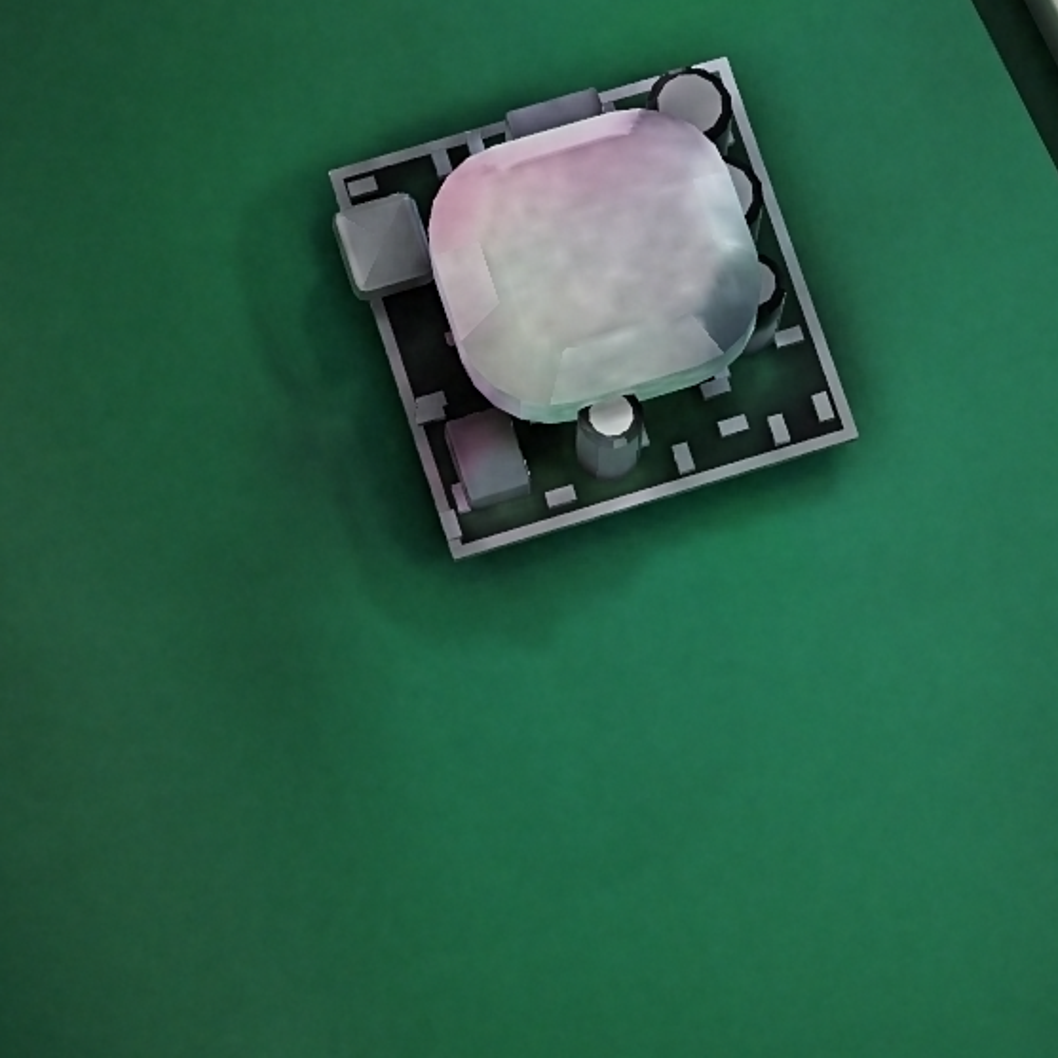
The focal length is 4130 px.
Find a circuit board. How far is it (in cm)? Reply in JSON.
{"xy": [603, 358], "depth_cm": 36.8}
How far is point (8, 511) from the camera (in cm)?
38.4
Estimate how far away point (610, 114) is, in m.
0.376
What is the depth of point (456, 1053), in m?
0.373
